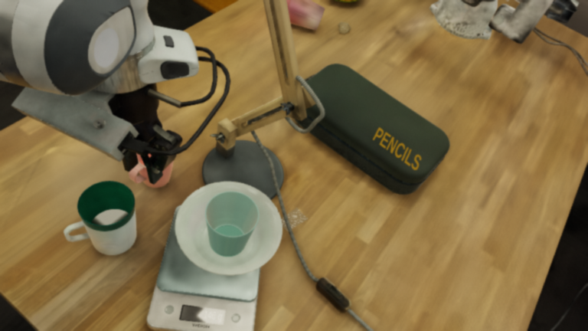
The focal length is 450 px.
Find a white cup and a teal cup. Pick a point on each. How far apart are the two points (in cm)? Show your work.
White cup: at (96, 211), depth ≈ 68.9 cm
Teal cup: at (225, 219), depth ≈ 71.4 cm
Offset across the image ≈ 19.3 cm
Depth offset = 71.4 - 68.9 = 2.5 cm
Distance = √(offset across the image² + depth offset²) = √(19.3² + 2.5²) = 19.5 cm
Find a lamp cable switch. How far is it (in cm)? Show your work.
Position in the image: (325, 284)
Edge pixels: (318, 280), (348, 309)
Apparent size = √((348 - 318)² + (309 - 280)²) = 42 px
Physical size ≈ 6.3 cm
Distance from the camera = focal length × physical size / apparent size = 450 × 6.3 / 42 = 67.5 cm
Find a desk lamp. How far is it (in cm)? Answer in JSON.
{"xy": [218, 168], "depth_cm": 81.6}
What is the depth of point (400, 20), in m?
1.250
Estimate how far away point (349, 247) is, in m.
0.782
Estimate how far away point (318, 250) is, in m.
0.767
